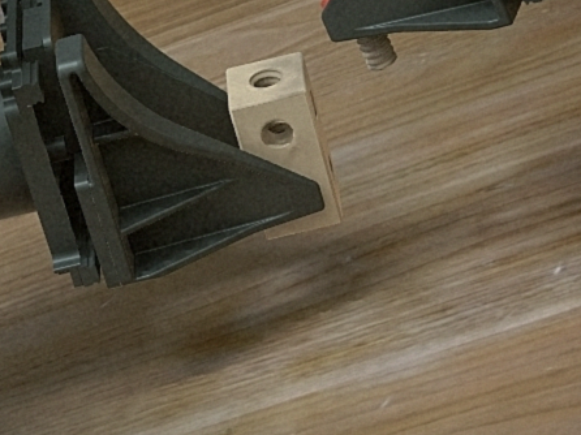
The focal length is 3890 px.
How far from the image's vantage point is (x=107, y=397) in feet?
4.907

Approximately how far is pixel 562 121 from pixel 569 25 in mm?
71

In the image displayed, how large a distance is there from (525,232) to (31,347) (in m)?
0.203

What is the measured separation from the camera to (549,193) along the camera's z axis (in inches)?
59.62

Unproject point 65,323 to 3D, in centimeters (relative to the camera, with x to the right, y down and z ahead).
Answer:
(-8.9, 4.2, 154.7)

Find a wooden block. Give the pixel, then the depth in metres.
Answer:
[293, 120], 1.448 metres

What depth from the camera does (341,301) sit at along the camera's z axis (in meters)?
1.499

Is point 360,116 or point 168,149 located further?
point 360,116

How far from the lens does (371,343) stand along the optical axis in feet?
4.823

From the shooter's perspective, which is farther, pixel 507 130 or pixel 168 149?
pixel 507 130

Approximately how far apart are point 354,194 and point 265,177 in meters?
0.108

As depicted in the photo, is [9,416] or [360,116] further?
[360,116]

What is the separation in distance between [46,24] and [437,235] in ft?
0.617

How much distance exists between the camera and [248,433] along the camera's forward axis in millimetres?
1448

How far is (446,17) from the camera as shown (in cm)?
140.7

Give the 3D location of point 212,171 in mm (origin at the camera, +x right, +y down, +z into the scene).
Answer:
(-29, -17, 1451)

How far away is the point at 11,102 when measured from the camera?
1.418 meters

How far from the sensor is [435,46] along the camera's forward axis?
5.349ft
